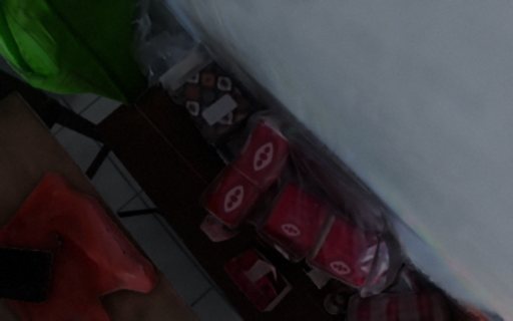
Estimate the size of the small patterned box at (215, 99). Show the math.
True size ≈ 11.9 cm
Opposite edges: (191, 117), (235, 85)
Size in pixels = √((235 - 191)² + (117 - 85)²) = 54 px
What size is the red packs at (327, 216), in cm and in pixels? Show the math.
True size ≈ 37.8 cm
Opposite edges: (234, 158), (402, 262)
Size in pixels = √((402 - 234)² + (262 - 158)²) = 198 px
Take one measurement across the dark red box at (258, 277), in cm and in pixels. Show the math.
True size ≈ 7.2 cm
Opposite edges: (243, 291), (272, 265)
Size in pixels = √((272 - 243)² + (291 - 265)²) = 39 px
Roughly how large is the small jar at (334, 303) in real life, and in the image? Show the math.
True size ≈ 4.0 cm
Opposite edges: (334, 292), (334, 313)
Size in pixels = 313 - 292 = 21 px
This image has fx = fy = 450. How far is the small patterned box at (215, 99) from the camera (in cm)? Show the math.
Distance from the camera = focal length × true size / size in pixels = 450 × 11.9 / 54 = 99.2 cm
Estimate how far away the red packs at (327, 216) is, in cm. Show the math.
Distance from the camera = focal length × true size / size in pixels = 450 × 37.8 / 198 = 85.9 cm
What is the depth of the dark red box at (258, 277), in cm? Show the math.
Distance from the camera = focal length × true size / size in pixels = 450 × 7.2 / 39 = 83.1 cm
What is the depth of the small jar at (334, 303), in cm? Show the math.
Distance from the camera = focal length × true size / size in pixels = 450 × 4.0 / 21 = 85.7 cm
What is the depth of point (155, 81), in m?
1.101
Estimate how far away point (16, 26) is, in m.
1.003
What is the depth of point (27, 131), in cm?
80.0
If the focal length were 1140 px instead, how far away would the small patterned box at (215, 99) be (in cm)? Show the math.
Distance from the camera = focal length × true size / size in pixels = 1140 × 11.9 / 54 = 251.2 cm
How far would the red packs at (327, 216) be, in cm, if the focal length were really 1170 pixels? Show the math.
Distance from the camera = focal length × true size / size in pixels = 1170 × 37.8 / 198 = 223.4 cm
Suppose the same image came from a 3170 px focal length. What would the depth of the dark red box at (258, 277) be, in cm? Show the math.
Distance from the camera = focal length × true size / size in pixels = 3170 × 7.2 / 39 = 585.2 cm
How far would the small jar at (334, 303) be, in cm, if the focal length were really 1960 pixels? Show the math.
Distance from the camera = focal length × true size / size in pixels = 1960 × 4.0 / 21 = 373.3 cm
